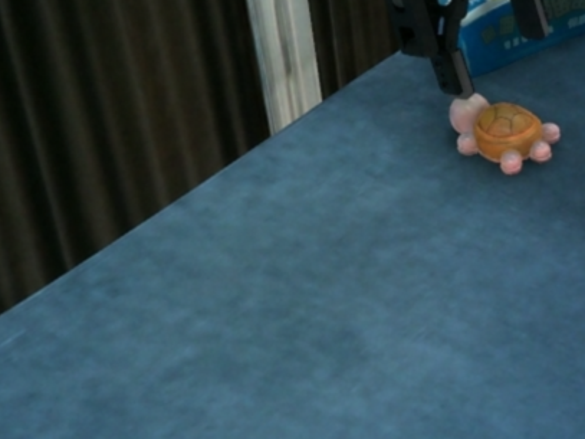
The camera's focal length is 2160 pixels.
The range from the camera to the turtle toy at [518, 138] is 1.52 meters.
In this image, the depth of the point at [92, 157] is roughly 1.61 meters.
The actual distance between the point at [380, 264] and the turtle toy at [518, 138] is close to 0.14 meters.
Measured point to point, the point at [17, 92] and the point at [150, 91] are 0.13 meters apart.
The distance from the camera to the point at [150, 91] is 1.63 meters.
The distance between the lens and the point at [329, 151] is 1.57 meters.
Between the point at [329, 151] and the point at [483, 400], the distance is 0.28 meters.
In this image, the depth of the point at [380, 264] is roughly 1.47 meters.
